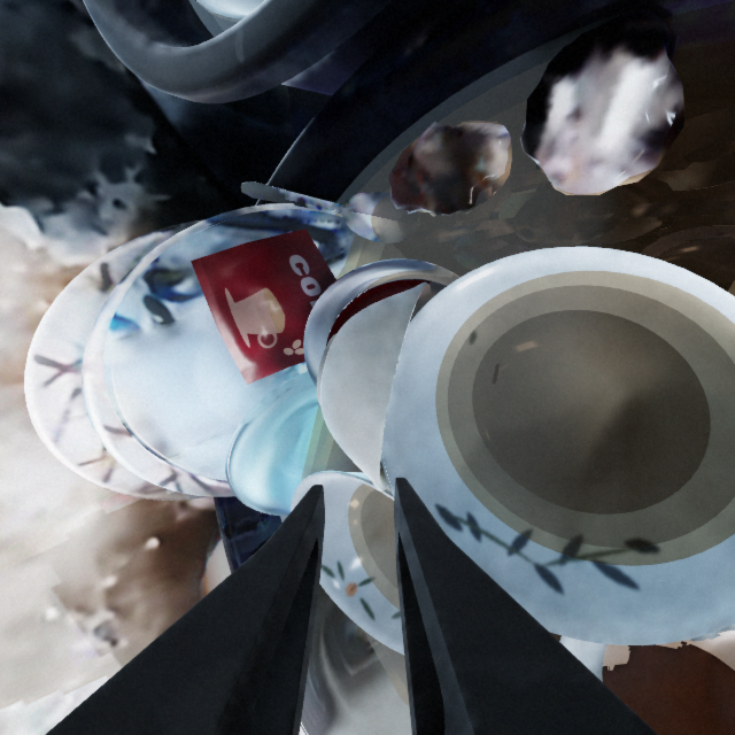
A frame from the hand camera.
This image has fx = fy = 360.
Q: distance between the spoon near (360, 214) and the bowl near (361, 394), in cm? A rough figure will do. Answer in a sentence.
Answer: A string stretched from the spoon near (360, 214) to the bowl near (361, 394) would measure 11 cm.
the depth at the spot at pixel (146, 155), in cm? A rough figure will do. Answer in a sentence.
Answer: The spot at pixel (146, 155) appears at a camera distance of 31 cm.
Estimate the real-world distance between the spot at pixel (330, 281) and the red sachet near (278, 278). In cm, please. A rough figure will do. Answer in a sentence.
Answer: A string stretched from the spot at pixel (330, 281) to the red sachet near (278, 278) would measure 3 cm.
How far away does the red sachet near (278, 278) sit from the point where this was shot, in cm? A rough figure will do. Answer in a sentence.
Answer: Relative to the camera, the red sachet near (278, 278) sits at a depth of 20 cm.
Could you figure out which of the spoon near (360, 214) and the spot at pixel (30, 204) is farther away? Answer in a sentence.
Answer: When the spoon near (360, 214) and the spot at pixel (30, 204) are compared by camera distance, the farther is the spot at pixel (30, 204).
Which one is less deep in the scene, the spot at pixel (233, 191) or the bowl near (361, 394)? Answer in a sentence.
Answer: Looking at the spot at pixel (233, 191) and the bowl near (361, 394), what sits nearer the lens is the bowl near (361, 394).
